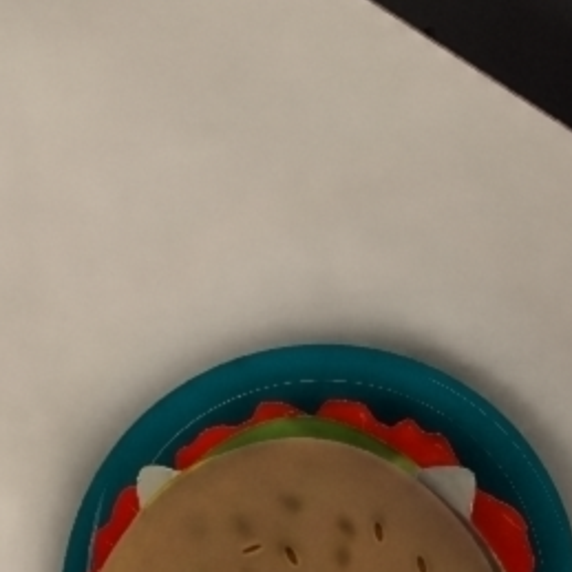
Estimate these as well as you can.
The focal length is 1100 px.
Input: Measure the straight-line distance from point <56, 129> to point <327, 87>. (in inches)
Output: 2 inches.
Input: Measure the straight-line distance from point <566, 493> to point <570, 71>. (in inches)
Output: 34 inches.
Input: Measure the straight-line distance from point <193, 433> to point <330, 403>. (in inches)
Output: 1 inch.
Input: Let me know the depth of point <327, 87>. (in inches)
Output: 9 inches.
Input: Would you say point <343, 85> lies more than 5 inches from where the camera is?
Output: Yes.
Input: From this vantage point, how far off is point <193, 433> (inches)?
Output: 8 inches.
